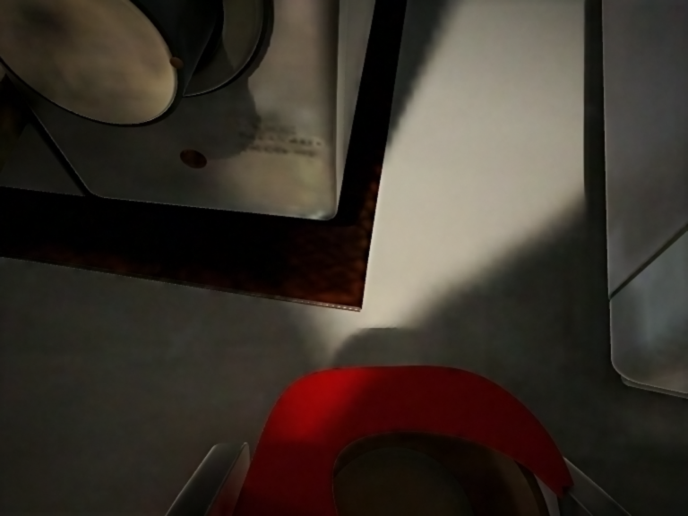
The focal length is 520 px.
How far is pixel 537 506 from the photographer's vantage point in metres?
0.08

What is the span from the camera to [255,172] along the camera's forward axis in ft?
0.40

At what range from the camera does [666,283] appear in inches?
4.10

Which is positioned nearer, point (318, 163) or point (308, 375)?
point (308, 375)

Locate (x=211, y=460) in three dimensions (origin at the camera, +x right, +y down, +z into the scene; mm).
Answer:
(-23, 36, 92)

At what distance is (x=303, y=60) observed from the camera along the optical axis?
0.300 feet

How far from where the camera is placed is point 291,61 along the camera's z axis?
0.302 ft

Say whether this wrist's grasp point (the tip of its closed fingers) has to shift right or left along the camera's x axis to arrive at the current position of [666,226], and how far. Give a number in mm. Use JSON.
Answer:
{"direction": "right", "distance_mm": 59}

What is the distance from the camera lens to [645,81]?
134 mm

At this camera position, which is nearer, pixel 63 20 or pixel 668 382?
pixel 63 20

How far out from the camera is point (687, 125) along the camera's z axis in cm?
10.8

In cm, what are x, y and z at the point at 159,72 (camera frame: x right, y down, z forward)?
(-2.6, -2.6, 7.4)

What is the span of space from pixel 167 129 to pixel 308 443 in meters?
0.07

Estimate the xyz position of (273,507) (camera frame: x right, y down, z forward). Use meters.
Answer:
(-0.011, 0.039, 0.081)

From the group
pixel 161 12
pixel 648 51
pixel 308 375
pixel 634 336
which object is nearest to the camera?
pixel 161 12

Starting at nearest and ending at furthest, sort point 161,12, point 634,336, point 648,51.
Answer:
point 161,12 < point 634,336 < point 648,51

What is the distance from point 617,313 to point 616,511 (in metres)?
0.06

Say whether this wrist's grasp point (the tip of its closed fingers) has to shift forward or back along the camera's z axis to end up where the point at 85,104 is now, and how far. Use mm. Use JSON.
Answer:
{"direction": "back", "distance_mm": 25}

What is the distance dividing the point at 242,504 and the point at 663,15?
5.81 inches

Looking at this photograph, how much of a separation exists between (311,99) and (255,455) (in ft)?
0.21

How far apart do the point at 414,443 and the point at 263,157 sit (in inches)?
3.00

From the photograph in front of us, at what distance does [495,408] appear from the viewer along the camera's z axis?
87 millimetres

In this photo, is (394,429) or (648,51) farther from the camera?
(648,51)

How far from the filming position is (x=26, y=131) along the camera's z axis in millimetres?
118

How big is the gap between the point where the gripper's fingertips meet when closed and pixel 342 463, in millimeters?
17

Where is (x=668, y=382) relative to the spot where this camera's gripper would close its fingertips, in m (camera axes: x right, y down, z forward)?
(0.063, -0.020, 0.007)

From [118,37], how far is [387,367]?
65 millimetres
